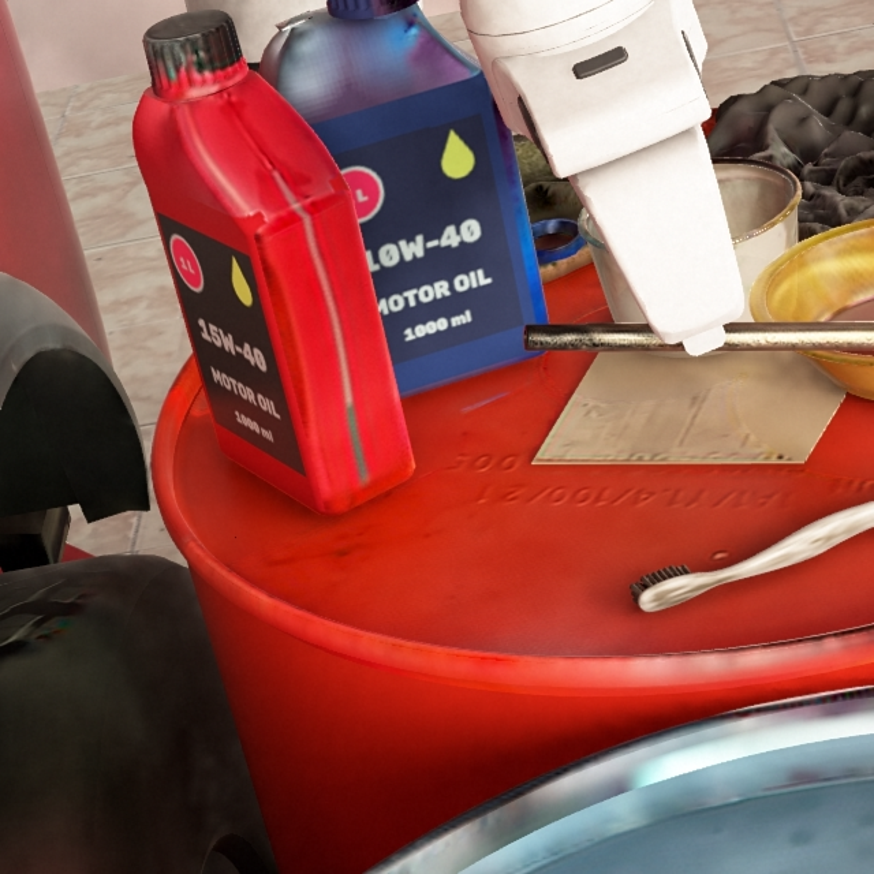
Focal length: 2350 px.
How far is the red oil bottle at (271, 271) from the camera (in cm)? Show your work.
Actual span: about 20.2 cm
Edge pixels: (219, 90), (341, 513)
Apparent span = sqrt((341 - 219)^2 + (513 - 90)^2) = 440 px
Depth = focal length * actual span / apparent span = 2350 * 20.2 / 440 = 107.9 cm
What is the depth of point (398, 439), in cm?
110.0
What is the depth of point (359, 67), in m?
1.107
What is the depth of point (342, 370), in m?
1.070
